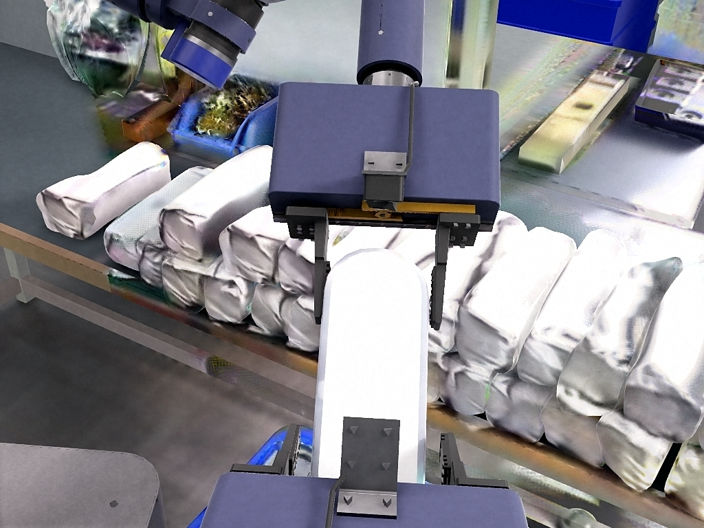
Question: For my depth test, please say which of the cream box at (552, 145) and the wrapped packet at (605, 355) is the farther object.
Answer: the cream box

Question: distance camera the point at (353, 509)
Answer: 37.9 cm

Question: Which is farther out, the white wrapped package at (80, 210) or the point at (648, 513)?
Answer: the white wrapped package at (80, 210)

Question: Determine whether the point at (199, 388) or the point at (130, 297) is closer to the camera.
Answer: the point at (130, 297)

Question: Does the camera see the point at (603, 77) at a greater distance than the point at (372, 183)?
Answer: yes

